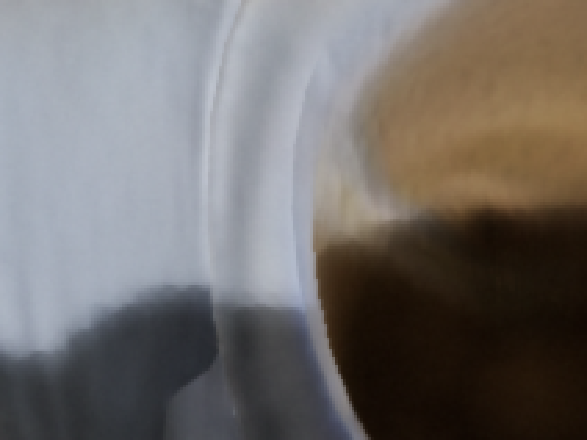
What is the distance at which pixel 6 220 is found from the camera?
0.267 feet

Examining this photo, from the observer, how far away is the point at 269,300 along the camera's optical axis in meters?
0.075

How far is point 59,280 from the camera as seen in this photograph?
0.081m

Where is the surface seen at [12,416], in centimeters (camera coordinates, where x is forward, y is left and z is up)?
(8.7, 1.7, -1.2)

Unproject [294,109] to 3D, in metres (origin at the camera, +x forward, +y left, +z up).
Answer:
(0.076, 0.000, 0.006)

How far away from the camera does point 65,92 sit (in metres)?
0.080

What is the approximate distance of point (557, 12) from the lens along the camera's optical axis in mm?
85

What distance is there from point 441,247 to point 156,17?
3.2cm

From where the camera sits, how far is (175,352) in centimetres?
8.0

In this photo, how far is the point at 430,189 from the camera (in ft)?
0.325

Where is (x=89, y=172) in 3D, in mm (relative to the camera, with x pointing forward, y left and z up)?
(79, 11, 3)

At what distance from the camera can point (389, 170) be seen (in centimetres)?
9.4

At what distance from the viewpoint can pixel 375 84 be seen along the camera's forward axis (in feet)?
0.276
